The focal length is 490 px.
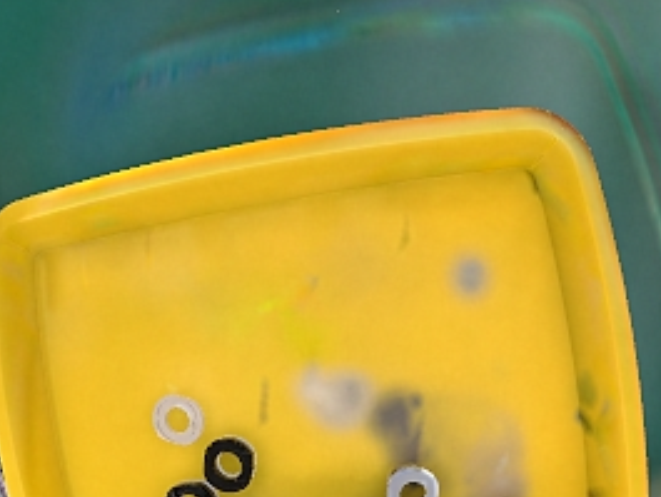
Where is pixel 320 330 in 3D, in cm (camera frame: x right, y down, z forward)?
(-0.5, 4.0, 23.6)

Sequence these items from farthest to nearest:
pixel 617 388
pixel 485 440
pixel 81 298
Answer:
1. pixel 81 298
2. pixel 485 440
3. pixel 617 388

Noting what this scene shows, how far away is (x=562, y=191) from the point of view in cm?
23.1

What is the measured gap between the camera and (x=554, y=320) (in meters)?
0.233

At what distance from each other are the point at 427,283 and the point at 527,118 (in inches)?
3.87

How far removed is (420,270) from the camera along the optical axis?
9.47 inches

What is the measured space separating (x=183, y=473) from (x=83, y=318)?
99 mm

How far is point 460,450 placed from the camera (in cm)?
22.2

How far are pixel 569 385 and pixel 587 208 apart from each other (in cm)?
9.2

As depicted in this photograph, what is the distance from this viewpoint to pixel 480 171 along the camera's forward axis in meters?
0.249

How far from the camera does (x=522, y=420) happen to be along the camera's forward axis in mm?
224

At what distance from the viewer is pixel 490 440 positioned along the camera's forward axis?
0.223m

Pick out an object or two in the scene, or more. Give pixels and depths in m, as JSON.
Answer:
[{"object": "white washer", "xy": [168, 435], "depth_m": 0.224}]

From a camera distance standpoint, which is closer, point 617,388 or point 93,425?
point 617,388

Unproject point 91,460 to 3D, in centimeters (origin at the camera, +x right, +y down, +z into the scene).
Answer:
(-13.2, 11.3, 22.6)

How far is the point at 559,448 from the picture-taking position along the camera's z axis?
0.220 m

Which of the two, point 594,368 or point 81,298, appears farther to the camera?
point 81,298

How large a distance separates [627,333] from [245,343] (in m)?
0.189
